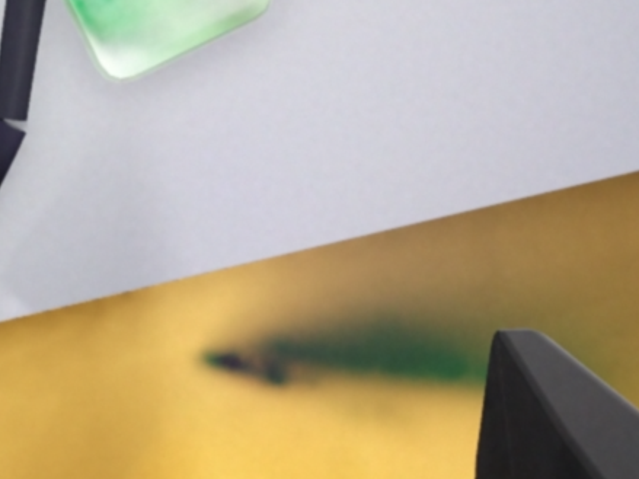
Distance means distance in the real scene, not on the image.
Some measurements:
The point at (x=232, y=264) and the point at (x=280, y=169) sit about 1.6 cm from each other.
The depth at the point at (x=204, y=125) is 18.2 cm.
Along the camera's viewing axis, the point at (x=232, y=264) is 18.7 cm out.
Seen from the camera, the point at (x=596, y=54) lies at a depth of 19.1 cm.
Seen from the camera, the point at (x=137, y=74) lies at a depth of 16.7 cm.
